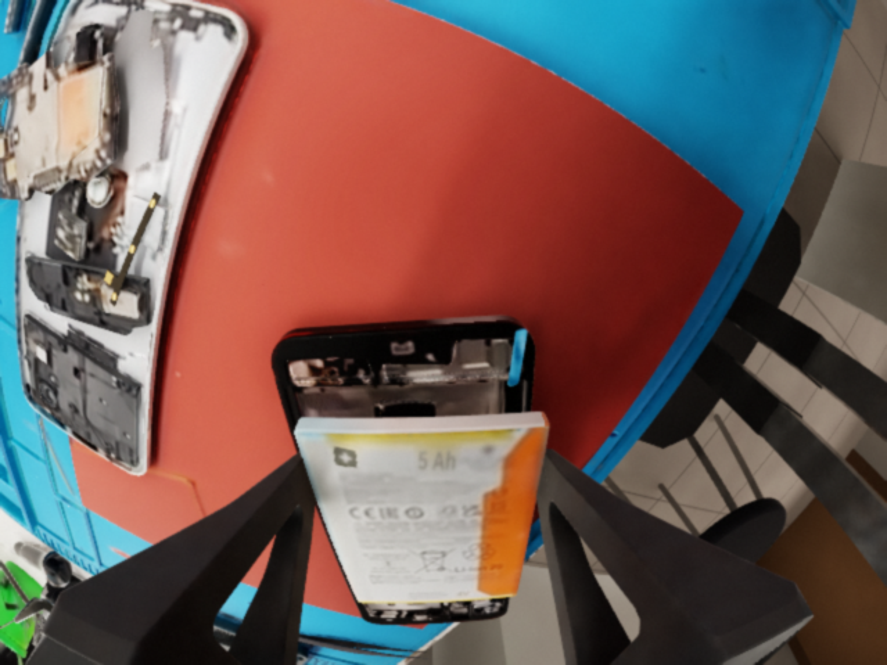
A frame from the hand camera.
How far forward of the tool tip is the black loudspeaker module at (71, 284), along the tool axis?
16 mm.
sideways move needed to align with the phone circuit board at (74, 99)?
Left by 98 mm.
Determine the axial distance between the fingertips and the phone circuit board.
12 mm.
The gripper should point straight at the black loudspeaker module at (71, 284). How far must it move in each in-plane direction?
Left by 116 mm; up by 54 mm.
Using the camera on my hand, how far up or down is the phone circuit board from where I point?
Up by 110 mm.
